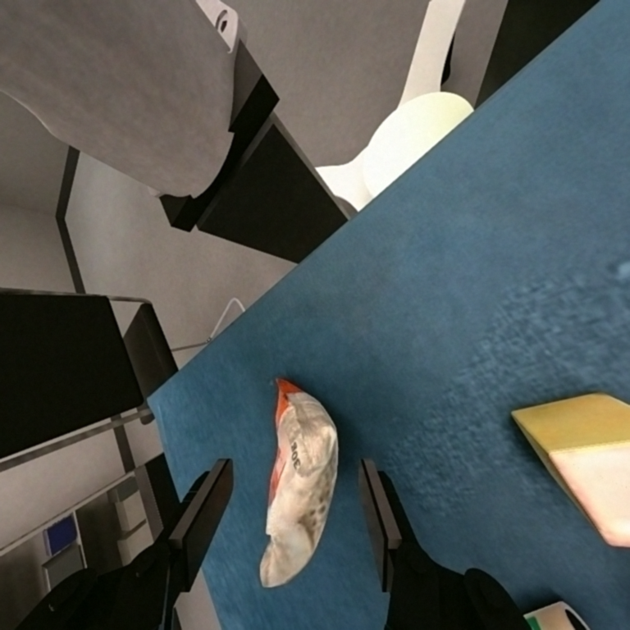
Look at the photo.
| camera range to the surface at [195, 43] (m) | 0.135 |
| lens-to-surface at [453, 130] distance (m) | 0.108 |
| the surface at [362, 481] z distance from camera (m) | 0.098 |
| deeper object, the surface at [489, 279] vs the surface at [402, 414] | surface at [402, 414] |
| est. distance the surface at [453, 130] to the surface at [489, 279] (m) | 0.089 |
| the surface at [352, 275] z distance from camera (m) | 0.140 |
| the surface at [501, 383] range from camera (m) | 0.104 |
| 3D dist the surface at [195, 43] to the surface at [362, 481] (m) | 0.309 |
